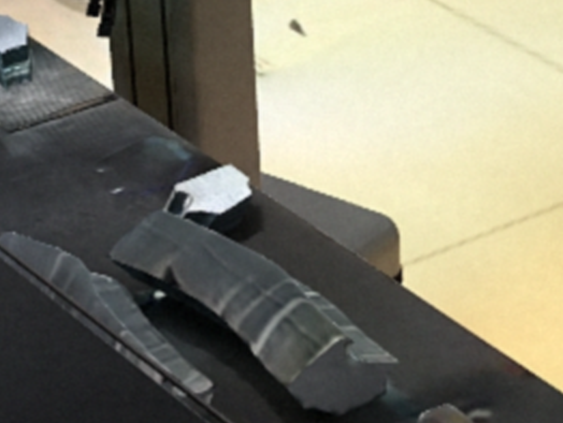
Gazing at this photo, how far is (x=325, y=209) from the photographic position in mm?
5010

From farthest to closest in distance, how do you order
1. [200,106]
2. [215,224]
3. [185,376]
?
[200,106], [215,224], [185,376]

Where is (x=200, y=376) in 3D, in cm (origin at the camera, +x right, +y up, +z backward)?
(-9.8, -20.2, -358.6)

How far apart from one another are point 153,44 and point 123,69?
99mm

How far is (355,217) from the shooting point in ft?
16.336

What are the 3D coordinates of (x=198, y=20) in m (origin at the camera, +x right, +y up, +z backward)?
(-0.131, 0.302, -4.636)

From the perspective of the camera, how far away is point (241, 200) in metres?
4.031

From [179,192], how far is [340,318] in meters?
0.427

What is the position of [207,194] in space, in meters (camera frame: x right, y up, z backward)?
(-0.102, 0.024, -4.051)

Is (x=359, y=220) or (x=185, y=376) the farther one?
(x=359, y=220)

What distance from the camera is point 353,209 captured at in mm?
5006

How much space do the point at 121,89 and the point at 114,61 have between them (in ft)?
0.161

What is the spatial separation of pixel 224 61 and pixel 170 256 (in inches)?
37.64

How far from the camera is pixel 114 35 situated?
4.754 m

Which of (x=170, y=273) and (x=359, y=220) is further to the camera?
(x=359, y=220)

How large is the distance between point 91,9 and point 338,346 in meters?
0.825

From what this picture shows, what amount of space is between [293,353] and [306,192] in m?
1.487

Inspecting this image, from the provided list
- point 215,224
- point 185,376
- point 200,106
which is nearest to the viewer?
point 185,376

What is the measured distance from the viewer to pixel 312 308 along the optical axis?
11.948ft

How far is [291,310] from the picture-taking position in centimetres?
365.2

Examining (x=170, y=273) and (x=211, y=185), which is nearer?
(x=170, y=273)

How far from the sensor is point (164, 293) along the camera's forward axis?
12.602ft

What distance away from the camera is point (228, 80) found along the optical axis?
15.558ft
